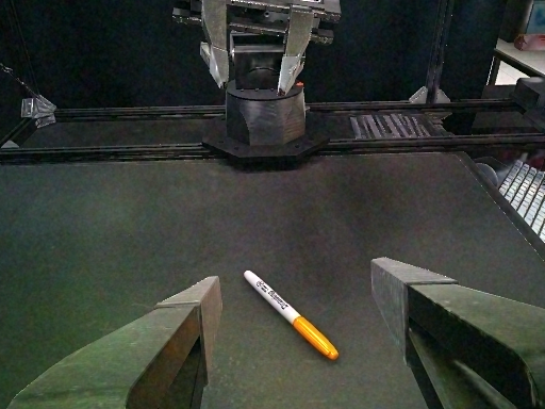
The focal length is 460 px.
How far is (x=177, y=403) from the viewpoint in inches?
4.45

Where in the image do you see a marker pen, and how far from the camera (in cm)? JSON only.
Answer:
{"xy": [266, 292], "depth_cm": 45.8}

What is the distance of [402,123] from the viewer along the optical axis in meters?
0.848

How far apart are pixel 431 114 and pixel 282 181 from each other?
37.9cm

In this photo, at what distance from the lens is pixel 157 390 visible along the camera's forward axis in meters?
0.088

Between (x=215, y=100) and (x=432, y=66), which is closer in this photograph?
(x=432, y=66)

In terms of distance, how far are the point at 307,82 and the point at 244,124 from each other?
0.293m

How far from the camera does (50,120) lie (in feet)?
2.832

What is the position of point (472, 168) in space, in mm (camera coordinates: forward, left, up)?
(695, -304, 54)

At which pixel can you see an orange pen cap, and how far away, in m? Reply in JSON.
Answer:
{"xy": [299, 324], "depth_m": 0.418}

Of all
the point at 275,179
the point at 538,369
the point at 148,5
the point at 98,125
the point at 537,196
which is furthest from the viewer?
the point at 537,196

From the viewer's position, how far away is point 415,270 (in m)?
0.130

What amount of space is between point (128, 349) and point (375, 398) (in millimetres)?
326

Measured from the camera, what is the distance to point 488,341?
3.30 inches

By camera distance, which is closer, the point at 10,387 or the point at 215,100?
the point at 10,387

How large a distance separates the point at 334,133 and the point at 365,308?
0.425m

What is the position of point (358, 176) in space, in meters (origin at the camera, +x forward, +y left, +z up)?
(0.678, -0.127, 0.042)

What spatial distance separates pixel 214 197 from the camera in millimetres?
632

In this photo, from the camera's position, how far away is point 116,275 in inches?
19.66
